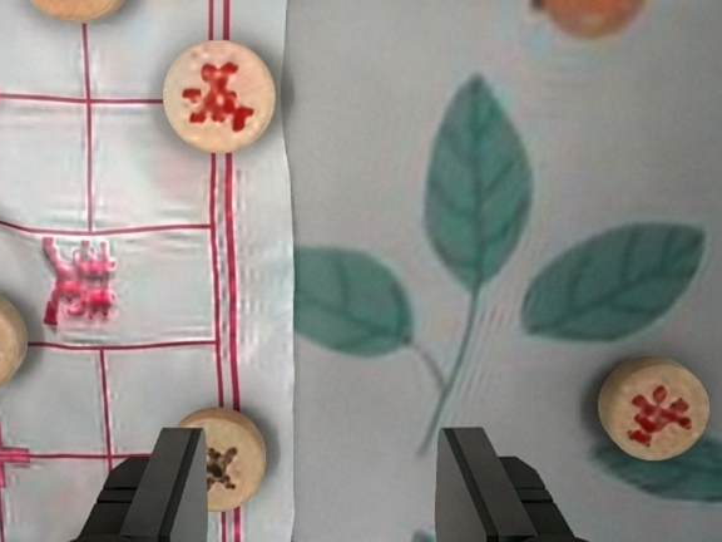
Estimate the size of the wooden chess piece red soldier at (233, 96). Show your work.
Real span ≈ 2.5 cm
Edge pixels: (162, 96), (275, 96)
Apparent span = 275 − 162 = 113 px
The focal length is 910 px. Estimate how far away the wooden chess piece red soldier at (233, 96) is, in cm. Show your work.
Distance from the camera = focal length × real span ÷ apparent span = 910 × 2.5 ÷ 113 = 20.1 cm
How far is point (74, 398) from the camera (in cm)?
22.6
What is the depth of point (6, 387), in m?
0.23
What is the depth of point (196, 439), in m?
0.14
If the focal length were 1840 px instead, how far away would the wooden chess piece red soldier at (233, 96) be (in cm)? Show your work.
Distance from the camera = focal length × real span ÷ apparent span = 1840 × 2.5 ÷ 113 = 40.7 cm
